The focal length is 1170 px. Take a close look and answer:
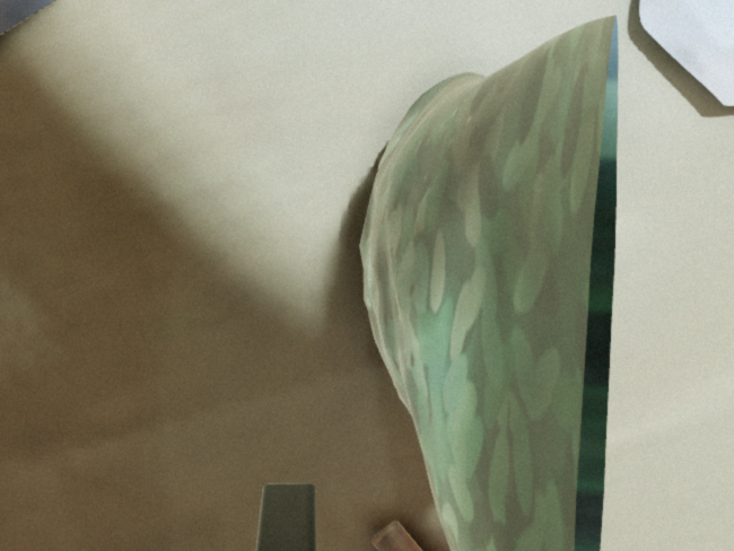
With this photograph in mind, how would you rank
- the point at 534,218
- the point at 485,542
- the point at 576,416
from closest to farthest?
the point at 576,416 < the point at 534,218 < the point at 485,542

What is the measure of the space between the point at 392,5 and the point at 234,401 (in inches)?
5.37

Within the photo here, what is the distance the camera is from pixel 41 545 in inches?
15.54

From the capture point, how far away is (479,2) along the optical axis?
1.168 ft

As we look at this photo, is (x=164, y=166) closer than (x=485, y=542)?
No

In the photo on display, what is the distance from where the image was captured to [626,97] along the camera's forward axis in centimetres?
36.3

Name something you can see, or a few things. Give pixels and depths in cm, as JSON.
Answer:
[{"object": "green patterned pouch", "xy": [495, 419], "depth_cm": 22.0}, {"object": "spoon", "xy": [12, 6], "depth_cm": 35.1}]

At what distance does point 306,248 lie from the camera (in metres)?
0.37

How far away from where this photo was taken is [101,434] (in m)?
0.39

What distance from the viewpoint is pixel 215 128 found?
364mm

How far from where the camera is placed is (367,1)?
356 millimetres

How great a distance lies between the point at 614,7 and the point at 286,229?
0.12 metres

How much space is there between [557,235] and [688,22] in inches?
7.26

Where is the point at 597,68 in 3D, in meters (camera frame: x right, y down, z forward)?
(0.034, -0.031, 0.174)

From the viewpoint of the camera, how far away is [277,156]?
0.37 m

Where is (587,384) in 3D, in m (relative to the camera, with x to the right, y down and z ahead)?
(0.033, 0.016, 0.176)

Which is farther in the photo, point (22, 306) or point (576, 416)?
point (22, 306)

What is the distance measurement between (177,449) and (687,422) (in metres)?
0.17
